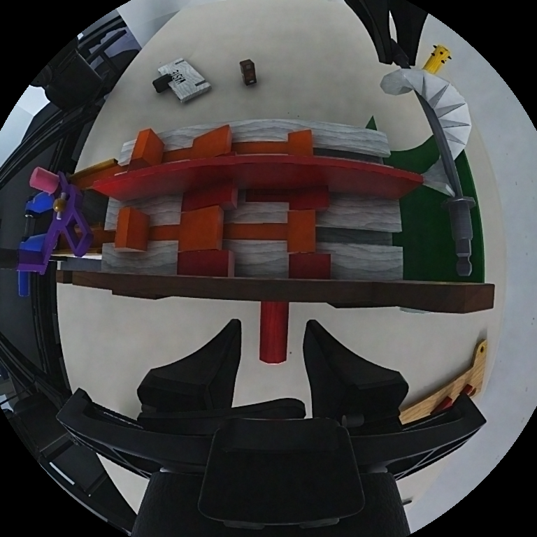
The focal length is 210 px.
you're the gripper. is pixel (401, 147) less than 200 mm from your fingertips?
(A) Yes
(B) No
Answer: B
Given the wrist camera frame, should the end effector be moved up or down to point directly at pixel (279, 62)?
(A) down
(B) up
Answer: B
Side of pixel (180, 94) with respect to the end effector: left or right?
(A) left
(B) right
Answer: A
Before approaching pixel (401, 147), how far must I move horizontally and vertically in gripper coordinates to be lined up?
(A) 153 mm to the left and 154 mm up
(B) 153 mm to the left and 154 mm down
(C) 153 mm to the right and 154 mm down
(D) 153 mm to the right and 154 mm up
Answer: D
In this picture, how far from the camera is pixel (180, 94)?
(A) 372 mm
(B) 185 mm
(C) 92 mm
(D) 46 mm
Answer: B
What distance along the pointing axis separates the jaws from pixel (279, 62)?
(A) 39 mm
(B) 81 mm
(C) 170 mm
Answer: C
